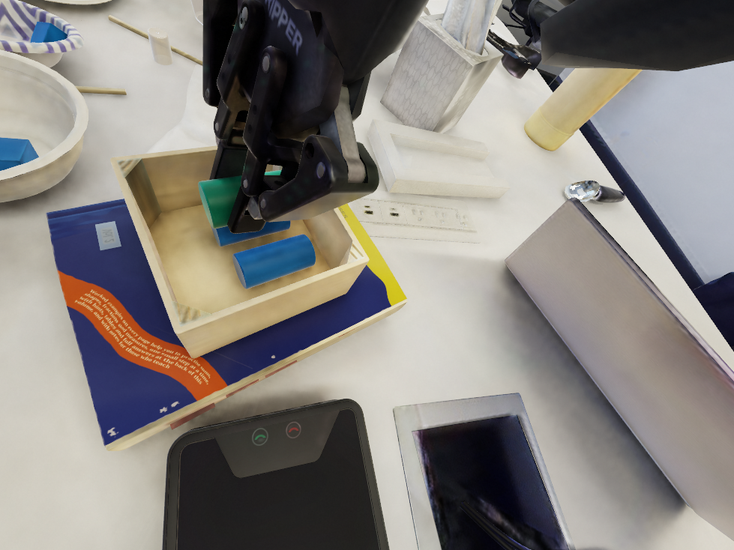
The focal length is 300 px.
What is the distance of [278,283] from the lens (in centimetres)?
25.5

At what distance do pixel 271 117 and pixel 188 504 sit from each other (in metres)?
0.197

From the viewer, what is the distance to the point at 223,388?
208mm

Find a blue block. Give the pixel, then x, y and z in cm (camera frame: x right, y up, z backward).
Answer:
(282,258), at (-6.7, 1.3, -23.6)

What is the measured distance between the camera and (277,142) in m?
0.140

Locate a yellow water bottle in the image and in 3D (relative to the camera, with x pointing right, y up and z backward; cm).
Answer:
[570, 96], at (38.6, 34.1, -58.2)

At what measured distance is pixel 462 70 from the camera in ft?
1.377

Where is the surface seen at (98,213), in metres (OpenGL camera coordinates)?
(-0.215, 0.050, -0.236)

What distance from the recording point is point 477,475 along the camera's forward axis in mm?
289

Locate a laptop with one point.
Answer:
[671, 381]

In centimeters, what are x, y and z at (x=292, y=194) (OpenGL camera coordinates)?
(-3.2, 3.4, -12.6)

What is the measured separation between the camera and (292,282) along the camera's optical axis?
25.9cm

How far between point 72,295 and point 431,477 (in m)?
0.317

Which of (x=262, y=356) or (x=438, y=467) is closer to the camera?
(x=262, y=356)

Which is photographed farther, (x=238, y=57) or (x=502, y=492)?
(x=502, y=492)

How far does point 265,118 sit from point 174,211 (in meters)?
0.177

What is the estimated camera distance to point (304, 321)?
0.250 m

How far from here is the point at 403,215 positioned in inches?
16.33

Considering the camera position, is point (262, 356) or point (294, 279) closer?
point (262, 356)

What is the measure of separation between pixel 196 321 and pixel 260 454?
8.7 centimetres
